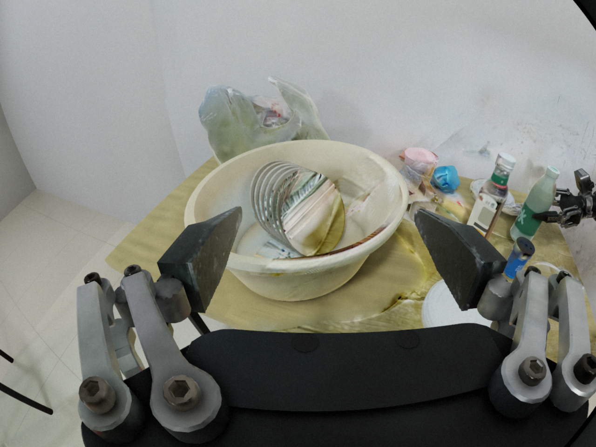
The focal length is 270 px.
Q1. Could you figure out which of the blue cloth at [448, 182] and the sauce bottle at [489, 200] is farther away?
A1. the blue cloth

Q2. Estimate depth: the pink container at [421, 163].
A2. 54.8 centimetres

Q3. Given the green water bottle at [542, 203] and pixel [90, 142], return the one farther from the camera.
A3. pixel [90, 142]

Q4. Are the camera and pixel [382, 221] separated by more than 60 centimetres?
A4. no

